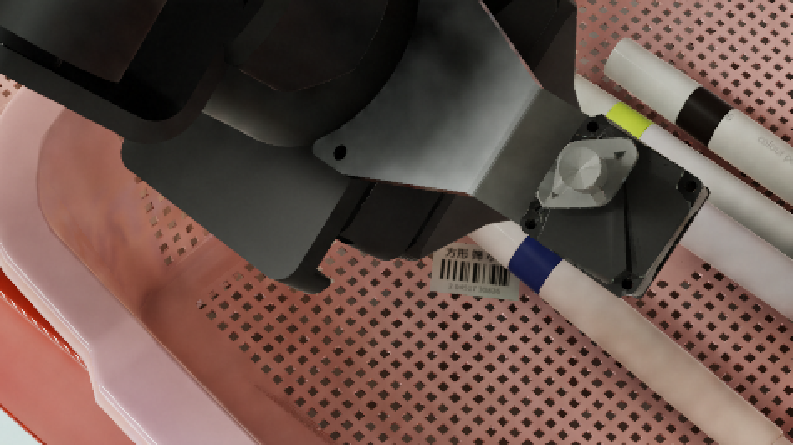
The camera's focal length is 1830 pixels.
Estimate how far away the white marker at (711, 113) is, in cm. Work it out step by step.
Real span ~ 1.5 cm
Edge pixels: (694, 138), (722, 98)
Apparent span = sqrt((722 - 694)**2 + (138 - 98)**2) = 49 px
Depth = focal length * real span / apparent span = 1830 * 1.5 / 49 = 56.0 cm
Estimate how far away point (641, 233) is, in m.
0.331
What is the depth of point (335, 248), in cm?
56.7
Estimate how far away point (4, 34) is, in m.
0.329
